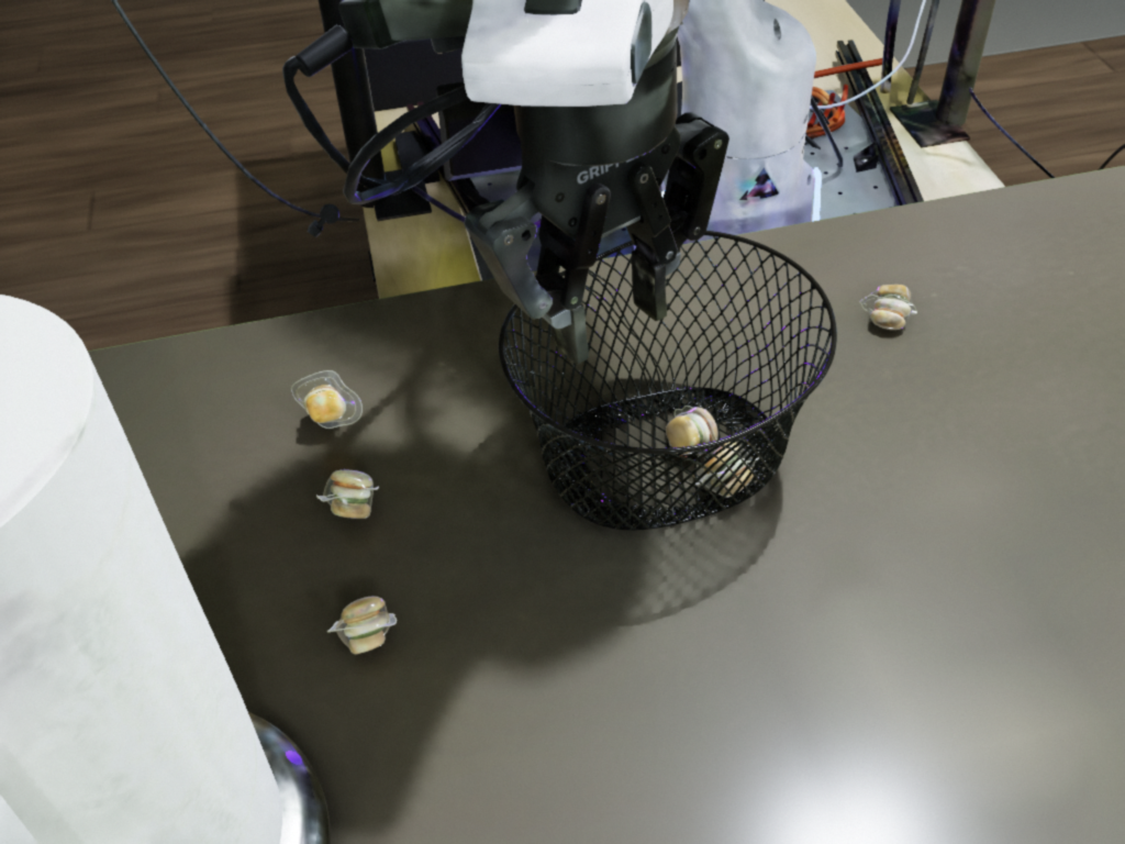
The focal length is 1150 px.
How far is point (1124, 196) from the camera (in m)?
0.915
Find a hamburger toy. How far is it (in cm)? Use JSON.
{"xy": [892, 306], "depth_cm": 79.7}
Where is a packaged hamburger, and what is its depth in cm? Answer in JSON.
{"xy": [324, 407], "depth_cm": 74.3}
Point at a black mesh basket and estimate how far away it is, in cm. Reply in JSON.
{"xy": [789, 415], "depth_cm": 64.2}
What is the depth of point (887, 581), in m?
0.665
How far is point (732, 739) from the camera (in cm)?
59.9
